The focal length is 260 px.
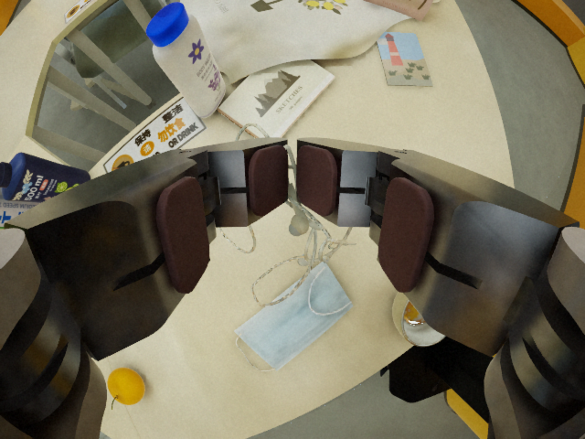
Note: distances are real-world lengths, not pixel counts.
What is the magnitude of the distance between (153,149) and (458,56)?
0.649 meters

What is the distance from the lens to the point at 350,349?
38.3 centimetres

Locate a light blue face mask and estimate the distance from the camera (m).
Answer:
(312,315), 0.374 m

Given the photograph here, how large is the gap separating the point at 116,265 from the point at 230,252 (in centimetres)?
34.3

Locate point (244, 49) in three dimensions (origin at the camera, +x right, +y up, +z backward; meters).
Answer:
(-0.081, 0.285, -0.360)

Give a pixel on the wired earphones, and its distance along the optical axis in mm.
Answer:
(300, 223), 146 mm

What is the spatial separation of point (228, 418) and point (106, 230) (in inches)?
20.11

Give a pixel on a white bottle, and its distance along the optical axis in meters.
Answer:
(196,72), 0.264 meters

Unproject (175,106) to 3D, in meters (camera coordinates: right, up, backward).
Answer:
(-0.200, 0.194, -0.379)

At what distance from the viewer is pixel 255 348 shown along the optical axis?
375mm

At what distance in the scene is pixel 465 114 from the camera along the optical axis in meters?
0.397

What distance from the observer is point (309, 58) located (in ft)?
1.186

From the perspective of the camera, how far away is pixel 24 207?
0.251 meters

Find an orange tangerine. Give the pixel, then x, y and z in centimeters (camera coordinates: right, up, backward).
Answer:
[122,390], at (-29.9, -29.9, -30.7)

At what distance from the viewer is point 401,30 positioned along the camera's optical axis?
0.395 metres

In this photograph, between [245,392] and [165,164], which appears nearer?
[165,164]

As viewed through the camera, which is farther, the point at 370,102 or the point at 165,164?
the point at 370,102

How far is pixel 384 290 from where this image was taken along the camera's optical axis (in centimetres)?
38.6

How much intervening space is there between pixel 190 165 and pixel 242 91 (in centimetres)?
36.1

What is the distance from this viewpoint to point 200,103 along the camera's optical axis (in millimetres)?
328

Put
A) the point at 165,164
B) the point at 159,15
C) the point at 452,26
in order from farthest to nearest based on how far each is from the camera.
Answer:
the point at 452,26, the point at 159,15, the point at 165,164
